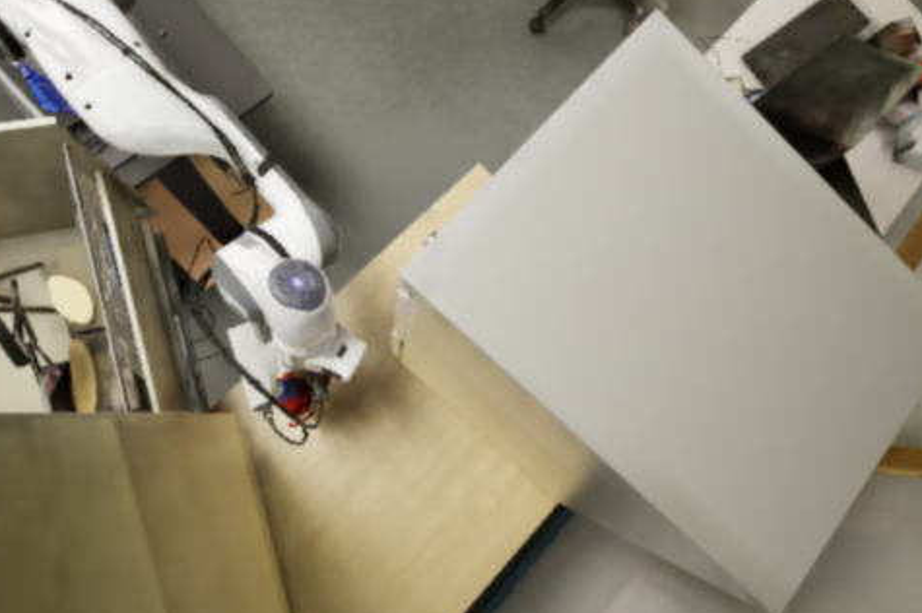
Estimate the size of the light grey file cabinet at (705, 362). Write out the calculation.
Actual size ≈ 46.7 cm
Edges: (506, 163), (849, 505)
Apparent size = sqrt((849 - 506)^2 + (505 - 163)^2) = 484 px
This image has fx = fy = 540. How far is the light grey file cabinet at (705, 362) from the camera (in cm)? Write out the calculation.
Distance = focal length * actual size / apparent size = 540 * 46.7 / 484 = 52.1 cm
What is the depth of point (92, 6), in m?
0.571
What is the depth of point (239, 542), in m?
0.857
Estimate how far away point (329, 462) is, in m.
1.079
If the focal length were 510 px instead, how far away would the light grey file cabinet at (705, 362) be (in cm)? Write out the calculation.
Distance = focal length * actual size / apparent size = 510 * 46.7 / 484 = 49.2 cm
